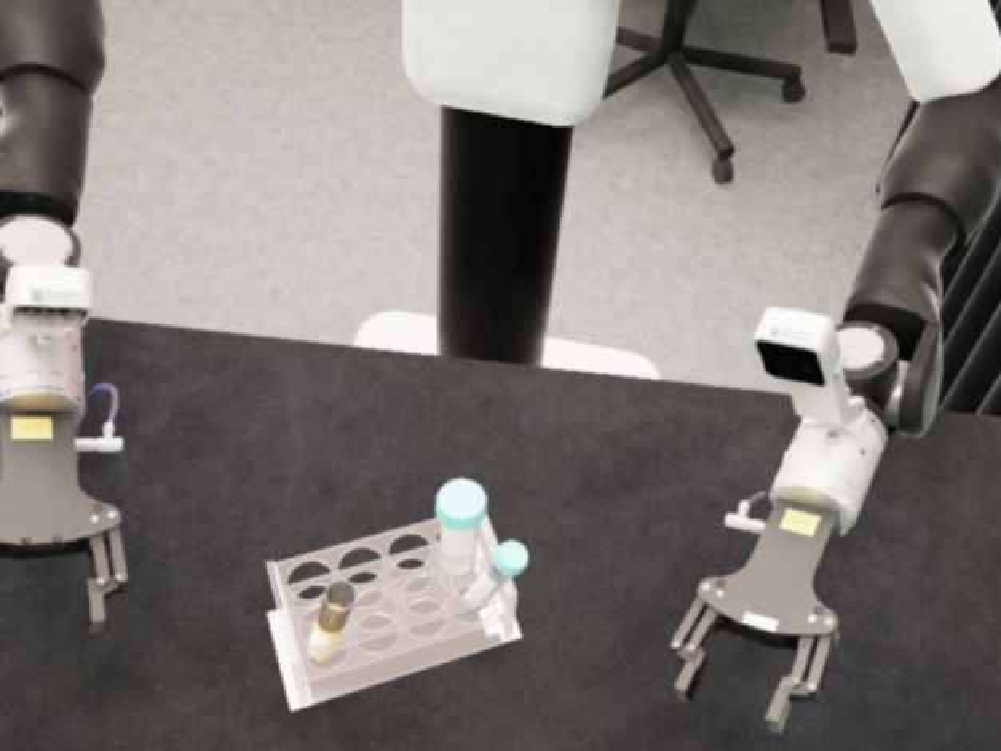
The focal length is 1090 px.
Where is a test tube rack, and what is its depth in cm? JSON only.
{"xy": [403, 614], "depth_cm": 72.9}
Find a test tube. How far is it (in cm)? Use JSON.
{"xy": [328, 620], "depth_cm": 63.9}
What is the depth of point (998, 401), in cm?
165.0
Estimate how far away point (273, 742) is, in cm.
73.7
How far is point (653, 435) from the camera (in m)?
0.94
